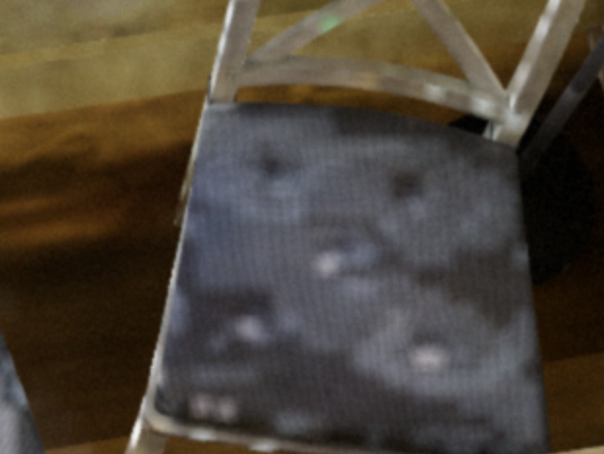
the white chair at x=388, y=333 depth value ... 224 centimeters
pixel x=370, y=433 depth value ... 219 centimeters
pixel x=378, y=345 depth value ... 223 centimeters
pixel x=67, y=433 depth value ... 262 centimeters
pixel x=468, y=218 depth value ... 230 centimeters
